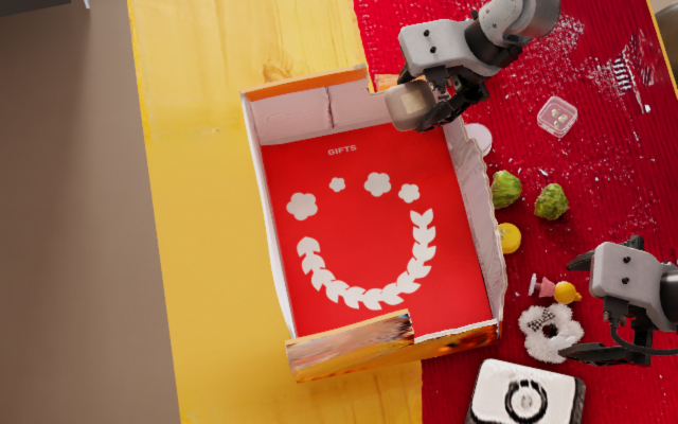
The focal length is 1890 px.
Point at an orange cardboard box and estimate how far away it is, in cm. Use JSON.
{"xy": [413, 288], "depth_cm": 199.2}
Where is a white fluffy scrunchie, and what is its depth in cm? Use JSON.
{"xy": [557, 318], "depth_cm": 196.4}
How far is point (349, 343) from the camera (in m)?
1.893
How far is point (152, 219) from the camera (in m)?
2.864
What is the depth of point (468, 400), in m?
1.944
